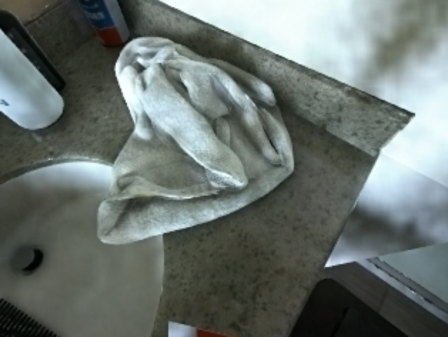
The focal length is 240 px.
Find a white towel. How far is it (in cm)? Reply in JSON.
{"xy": [193, 112], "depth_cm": 30.6}
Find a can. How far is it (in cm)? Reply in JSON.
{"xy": [112, 30], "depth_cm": 44.6}
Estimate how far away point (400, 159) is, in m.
0.339
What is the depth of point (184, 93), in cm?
36.2
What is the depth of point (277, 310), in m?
0.267
